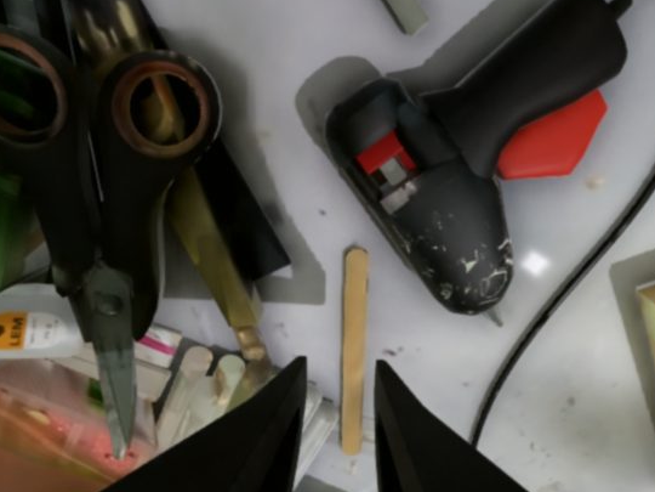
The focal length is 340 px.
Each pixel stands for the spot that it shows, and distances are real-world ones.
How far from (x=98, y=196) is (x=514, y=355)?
6.75 inches

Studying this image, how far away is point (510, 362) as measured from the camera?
0.141 meters

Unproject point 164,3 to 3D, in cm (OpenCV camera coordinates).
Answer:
(-5.2, -7.8, 10.7)

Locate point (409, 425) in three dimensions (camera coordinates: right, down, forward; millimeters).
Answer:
(16, 34, 67)

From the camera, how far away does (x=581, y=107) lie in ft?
0.310

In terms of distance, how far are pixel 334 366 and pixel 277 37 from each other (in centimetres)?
12.8

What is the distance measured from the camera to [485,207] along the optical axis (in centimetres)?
10.1

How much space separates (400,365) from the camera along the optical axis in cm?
14.9

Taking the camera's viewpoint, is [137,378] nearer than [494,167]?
No

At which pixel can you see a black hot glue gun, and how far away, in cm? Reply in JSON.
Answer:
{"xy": [445, 208], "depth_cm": 10.2}

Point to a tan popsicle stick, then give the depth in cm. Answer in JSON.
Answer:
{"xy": [354, 413], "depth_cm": 15.7}

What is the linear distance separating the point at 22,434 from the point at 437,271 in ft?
0.595

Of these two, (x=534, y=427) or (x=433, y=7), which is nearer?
(x=433, y=7)

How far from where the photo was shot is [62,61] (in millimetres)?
91

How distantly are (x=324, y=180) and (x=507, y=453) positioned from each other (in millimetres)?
150

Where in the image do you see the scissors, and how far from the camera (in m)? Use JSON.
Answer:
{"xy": [106, 260], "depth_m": 0.114}

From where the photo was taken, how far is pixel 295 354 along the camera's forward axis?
152 millimetres

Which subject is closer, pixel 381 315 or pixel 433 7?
pixel 433 7

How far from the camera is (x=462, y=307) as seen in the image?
0.375 feet

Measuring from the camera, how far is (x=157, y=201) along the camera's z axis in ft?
0.355
